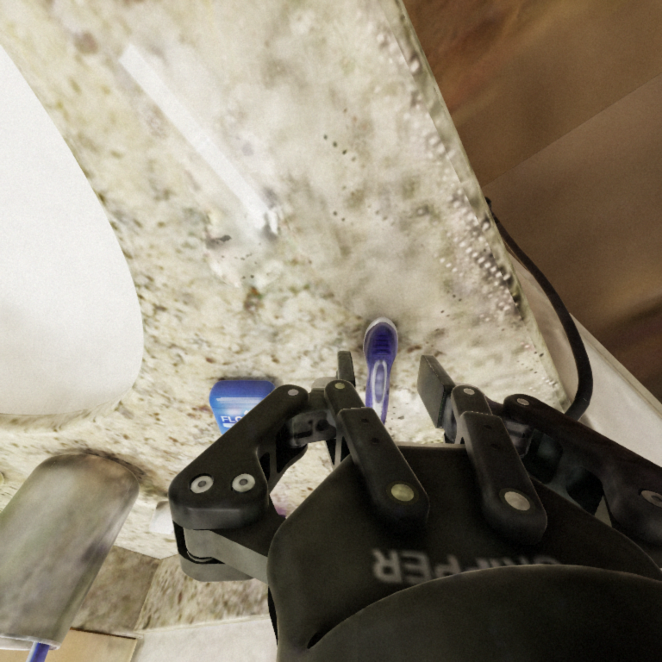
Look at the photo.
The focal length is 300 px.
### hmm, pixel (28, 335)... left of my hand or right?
Left

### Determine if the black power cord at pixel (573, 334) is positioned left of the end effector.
No

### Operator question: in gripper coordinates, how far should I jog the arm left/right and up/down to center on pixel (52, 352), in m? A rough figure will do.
Left by 0.31 m, down by 0.05 m

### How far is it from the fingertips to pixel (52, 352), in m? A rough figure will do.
Roughly 0.34 m

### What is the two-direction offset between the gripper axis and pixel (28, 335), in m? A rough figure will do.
Left by 0.35 m, down by 0.03 m

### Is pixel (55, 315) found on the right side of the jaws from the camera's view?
No

